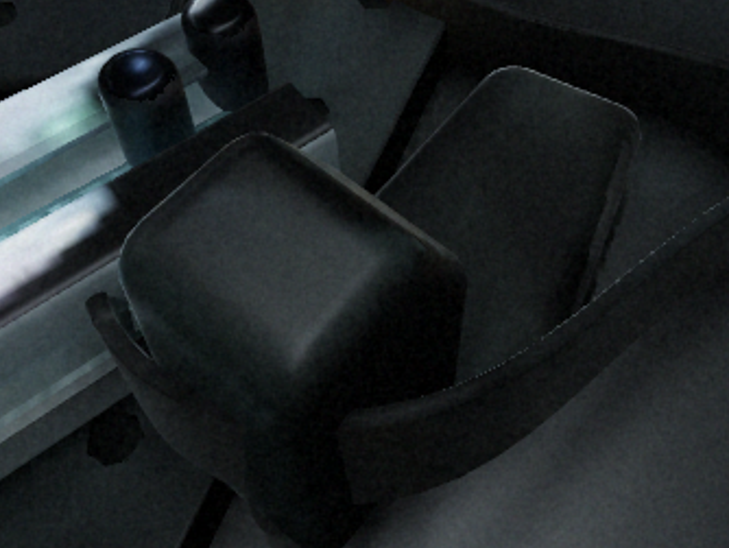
Check whether the distance from the camera to the spot at pixel (x=127, y=206) exceeds 0.07 m. True or false?
true
Quick one: the spot at pixel (x=138, y=448) or the spot at pixel (x=664, y=206), which is farther out from the camera? Use a full sentence.
Of the spot at pixel (x=664, y=206) and the spot at pixel (x=138, y=448), the more distant from the viewpoint is the spot at pixel (x=664, y=206).
So how far is the spot at pixel (x=719, y=169) from the spot at pixel (x=664, y=206)? Use a full sentence.
Measured point to point, the spot at pixel (x=719, y=169) and the spot at pixel (x=664, y=206) are 0.012 m apart.
What's the camera's distance to the spot at pixel (x=719, y=169)? Use a full sentence.
The depth of the spot at pixel (x=719, y=169) is 0.133 m.
So how far away from us is the spot at pixel (x=105, y=365) in this picture? Use a full sentence.
Along the camera's viewing axis, the spot at pixel (x=105, y=365) is 0.099 m out.
Say whether the spot at pixel (x=132, y=348) is located less than 0.05 m from the camera that shot this. True or false?
false
